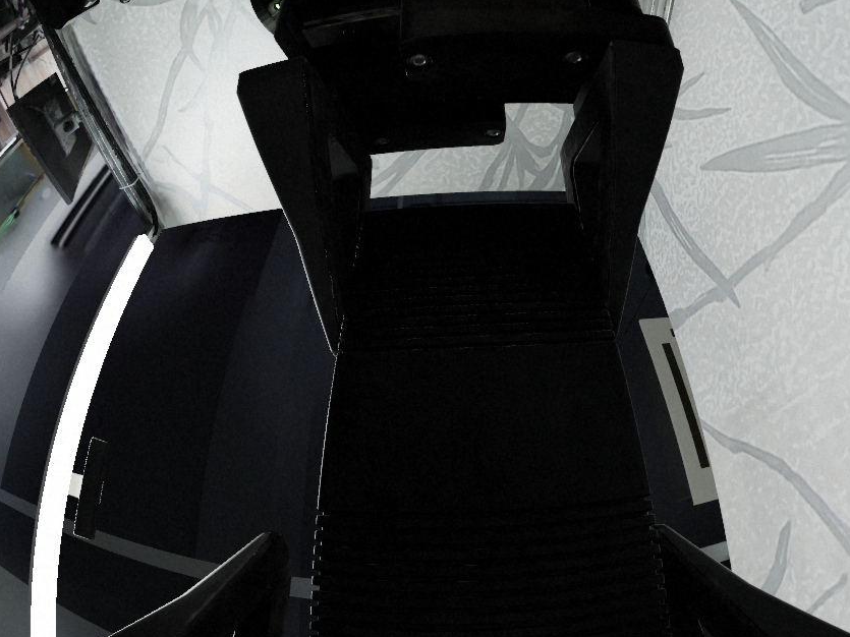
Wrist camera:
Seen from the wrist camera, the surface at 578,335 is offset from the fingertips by three centimetres right.
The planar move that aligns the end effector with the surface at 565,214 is three centimetres right and seven centimetres up.
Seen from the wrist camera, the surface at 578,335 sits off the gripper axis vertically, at five centimetres up.
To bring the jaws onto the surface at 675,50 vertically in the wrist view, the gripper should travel twelve centimetres up.
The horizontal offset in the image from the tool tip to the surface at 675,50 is five centimetres right.
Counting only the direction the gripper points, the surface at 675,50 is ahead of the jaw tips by four centimetres.
